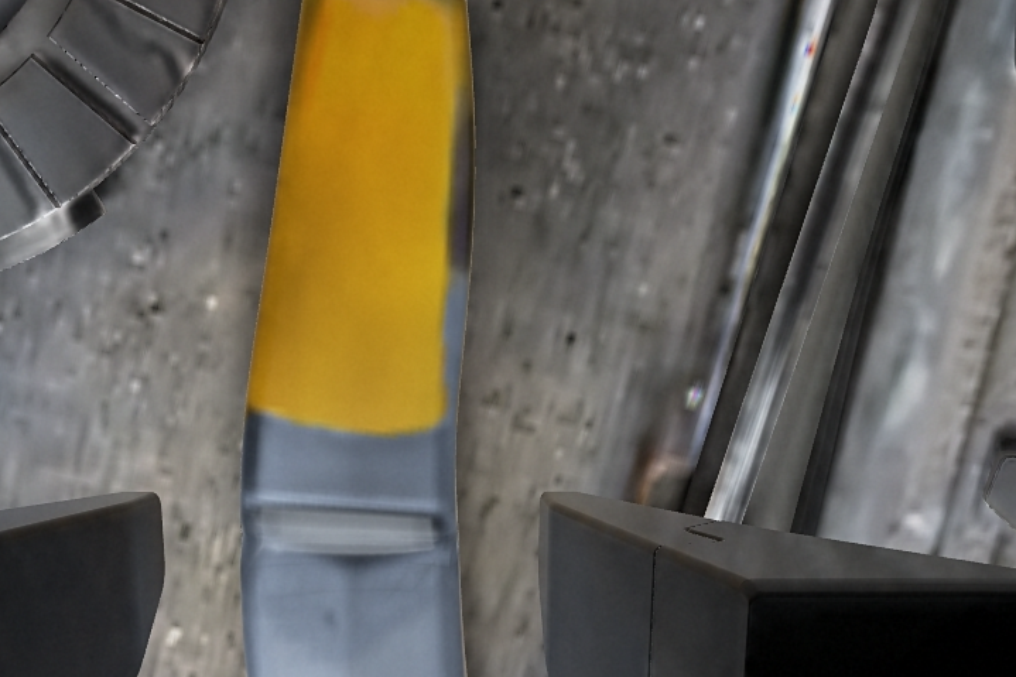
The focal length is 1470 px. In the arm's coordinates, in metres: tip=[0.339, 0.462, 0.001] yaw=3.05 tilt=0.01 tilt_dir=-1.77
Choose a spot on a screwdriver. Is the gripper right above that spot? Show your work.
Screwdriver: at (736, 478)
Spot straight below the gripper: (353, 510)
Gap right in the picture: about 0.044 m
Gap up in the picture: about 0.001 m
Picture right, in the arm's axes = (cos(yaw), sin(yaw)) = (cos(3.05), sin(3.05)) = (-0.996, 0.091)
Picture up, in the arm's axes = (-sin(yaw), cos(yaw)) = (-0.091, -0.996)
Move = gap right * picture right + gap up * picture up = 0.044 * (-0.996, 0.091) + 0.001 * (-0.091, -0.996) = (-0.044, 0.003) m
Goal = tip + move = (0.339, 0.462) + (-0.044, 0.003) = (0.295, 0.465) m
Length of the move = sqrt((-0.044)^2 + 0.003^2) = 0.044 m
Lined up (within 0.02 m)? 0.044 >= 0.02, so no
